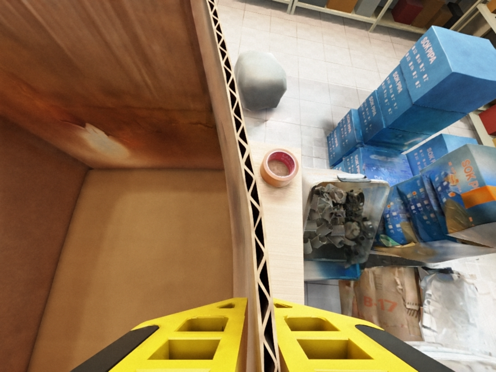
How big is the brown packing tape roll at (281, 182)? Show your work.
Actual size: about 10.6 cm
Opposite edges: (270, 185), (287, 150)
Apparent size = sqrt((287 - 270)^2 + (185 - 150)^2) = 39 px
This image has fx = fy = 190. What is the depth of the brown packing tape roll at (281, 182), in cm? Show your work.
Distance from the camera = focal length * actual size / apparent size = 190 * 10.6 / 39 = 51.6 cm
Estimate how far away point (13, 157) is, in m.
0.271
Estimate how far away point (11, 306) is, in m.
0.266
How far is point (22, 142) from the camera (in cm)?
28.0
